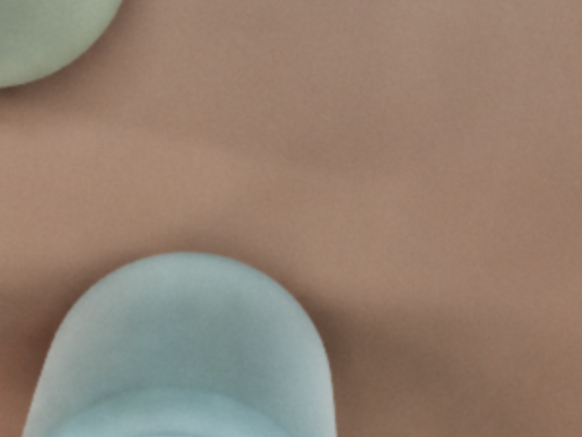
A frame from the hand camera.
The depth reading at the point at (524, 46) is 213 millimetres.
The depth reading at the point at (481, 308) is 221 millimetres.
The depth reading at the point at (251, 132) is 209 millimetres.
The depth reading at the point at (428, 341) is 220 millimetres.
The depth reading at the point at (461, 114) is 214 millimetres.
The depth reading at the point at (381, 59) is 210 millimetres.
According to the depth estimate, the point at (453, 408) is 223 millimetres from the camera.
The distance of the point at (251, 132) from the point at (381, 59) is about 38 millimetres.
